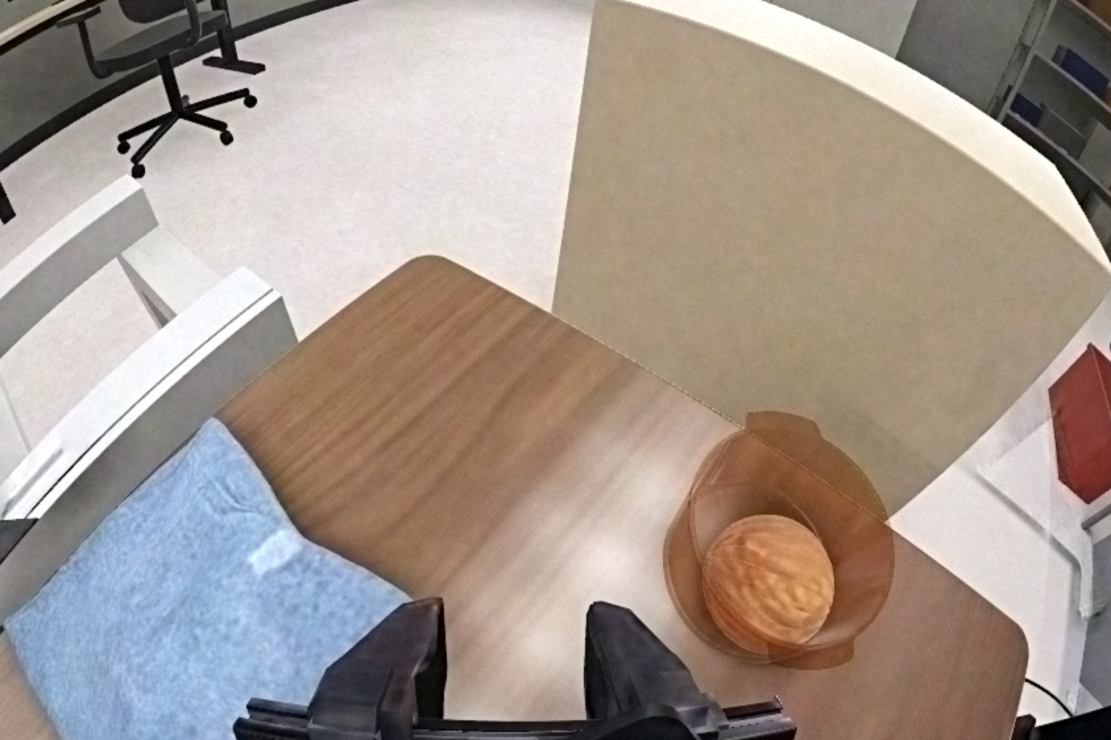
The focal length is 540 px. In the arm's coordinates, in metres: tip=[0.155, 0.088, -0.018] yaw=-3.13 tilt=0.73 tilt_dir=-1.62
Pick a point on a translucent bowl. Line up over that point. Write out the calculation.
Translucent bowl: at (741, 479)
Going straight down, the gripper lands at: (506, 666)
Gap right in the image ~ 0.099 m
Gap up in the image ~ 0.072 m
Image right, in the arm's axes = (cos(yaw), sin(yaw)) = (cos(-3.13), sin(-3.13)) = (-1.000, -0.012)
Image up, in the arm's axes = (-sin(yaw), cos(yaw)) = (0.012, -1.000)
Move = gap right * image right + gap up * image up = 0.099 * (-1.000, -0.012) + 0.072 * (0.012, -1.000) = (-0.098, -0.073) m
Goal = tip + move = (0.155, 0.088) + (-0.098, -0.073) = (0.057, 0.015) m
Length of the move = sqrt((-0.098)**2 + (-0.073)**2) = 0.122 m
Lined up before moving (within 0.02 m)? 0.122 >= 0.02, so no
